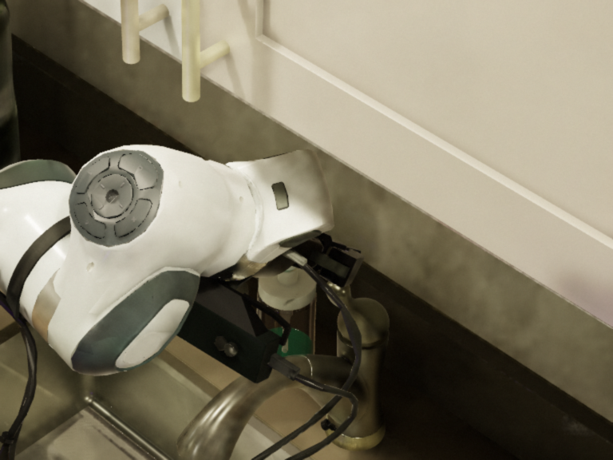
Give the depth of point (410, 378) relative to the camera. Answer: 171 cm.
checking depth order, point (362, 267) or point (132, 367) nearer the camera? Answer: Point (132, 367).
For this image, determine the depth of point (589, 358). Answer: 154 cm.
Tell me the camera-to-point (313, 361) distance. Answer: 151 cm.
